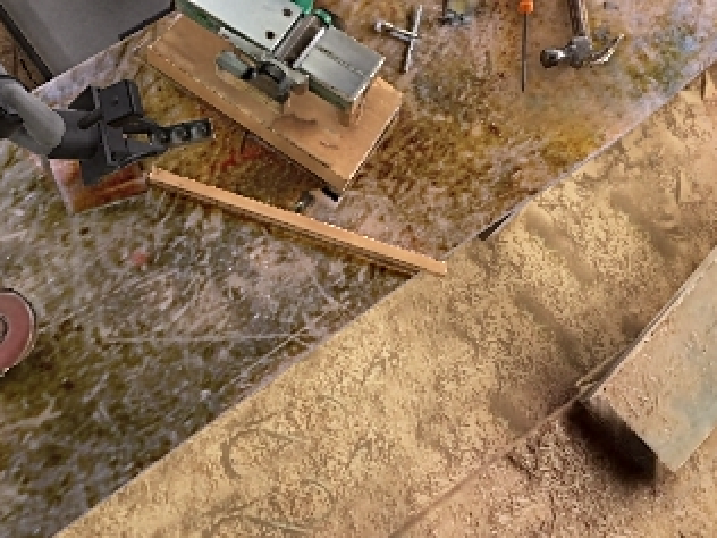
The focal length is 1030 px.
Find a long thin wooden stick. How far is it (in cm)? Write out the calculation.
Position in the image: (298, 223)
Opposite edges: (150, 174), (446, 271)
Apparent size = √((446 − 150)² + (271 − 174)²) = 311 px
Real size ≈ 41.9 cm
Distance from the camera = focal length × real size / apparent size = 1030 × 41.9 / 311 = 138.8 cm
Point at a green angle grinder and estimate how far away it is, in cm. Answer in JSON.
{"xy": [12, 325], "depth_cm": 120.7}
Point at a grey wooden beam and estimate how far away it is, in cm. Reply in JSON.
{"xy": [690, 330], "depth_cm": 225.8}
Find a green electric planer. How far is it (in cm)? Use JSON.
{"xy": [268, 41], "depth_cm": 128.2}
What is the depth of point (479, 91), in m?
1.50
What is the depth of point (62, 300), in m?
1.32
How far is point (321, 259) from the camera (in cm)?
140.5
